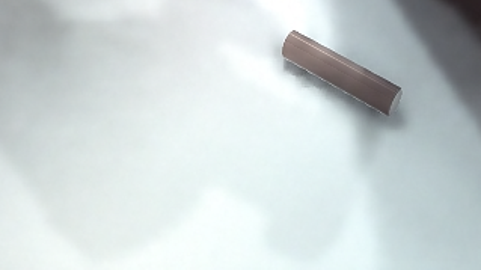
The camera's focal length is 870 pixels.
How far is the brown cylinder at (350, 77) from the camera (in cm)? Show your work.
Physical span ~ 5.8 cm
Endpoints: (285, 41), (397, 103)
Span in pixels = sqrt((397 - 285)**2 + (103 - 41)**2) = 128 px
Depth = focal length * physical span / span in pixels = 870 * 5.8 / 128 = 39.4 cm
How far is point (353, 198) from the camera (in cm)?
35.9
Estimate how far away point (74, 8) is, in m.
0.435
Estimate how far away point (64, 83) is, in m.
0.400
